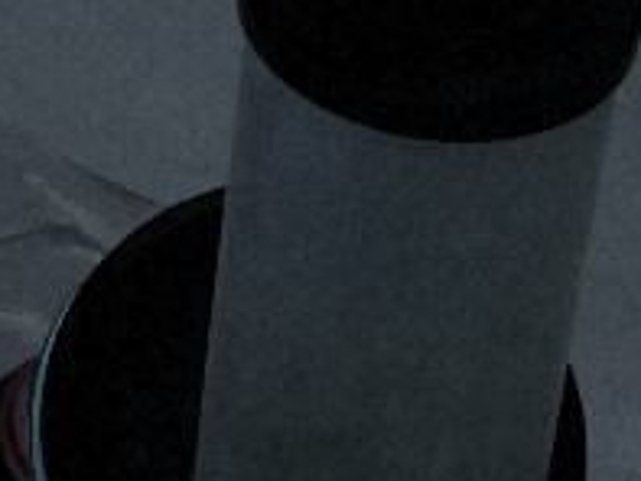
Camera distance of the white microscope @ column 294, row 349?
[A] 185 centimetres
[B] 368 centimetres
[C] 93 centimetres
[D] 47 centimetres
[D]
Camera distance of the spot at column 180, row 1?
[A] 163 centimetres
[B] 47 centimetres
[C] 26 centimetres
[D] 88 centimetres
[D]
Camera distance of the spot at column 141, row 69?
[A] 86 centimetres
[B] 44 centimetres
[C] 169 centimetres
[A]
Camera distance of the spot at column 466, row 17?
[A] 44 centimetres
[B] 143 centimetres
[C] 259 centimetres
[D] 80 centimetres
[A]
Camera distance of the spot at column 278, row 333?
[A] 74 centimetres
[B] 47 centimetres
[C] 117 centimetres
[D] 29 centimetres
[B]
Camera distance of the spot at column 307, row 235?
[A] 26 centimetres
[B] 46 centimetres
[B]
